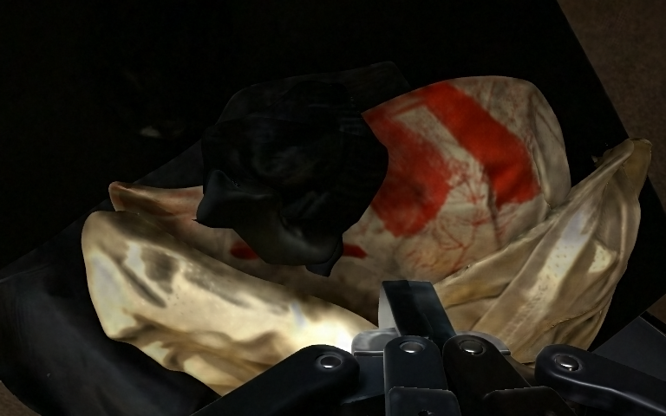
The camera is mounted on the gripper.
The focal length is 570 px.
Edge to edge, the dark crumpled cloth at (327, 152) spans 8 cm.
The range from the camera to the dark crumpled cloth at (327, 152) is 25 cm.
